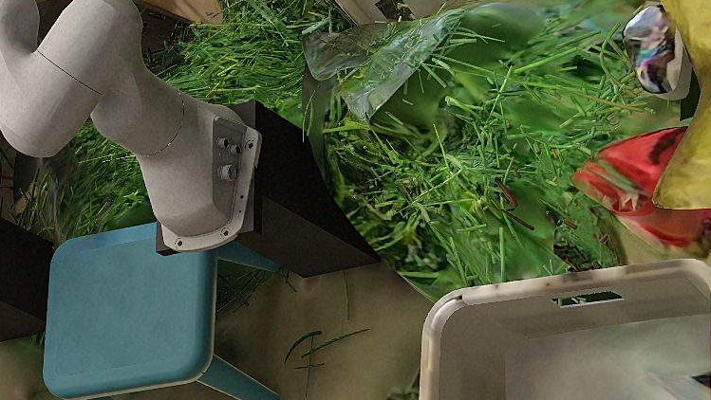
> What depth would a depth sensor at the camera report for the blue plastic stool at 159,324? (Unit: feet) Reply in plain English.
Roughly 14.5 feet from the viewpoint.
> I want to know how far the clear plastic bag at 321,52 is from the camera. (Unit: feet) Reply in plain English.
I'd estimate 14.1 feet.
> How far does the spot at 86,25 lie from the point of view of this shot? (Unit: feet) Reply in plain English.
Approximately 13.0 feet.
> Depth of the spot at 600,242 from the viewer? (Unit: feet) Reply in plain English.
Depth: 13.2 feet.
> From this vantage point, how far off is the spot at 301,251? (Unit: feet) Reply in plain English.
14.6 feet or so.
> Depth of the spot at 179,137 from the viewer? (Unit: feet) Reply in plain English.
Looks like 13.6 feet.
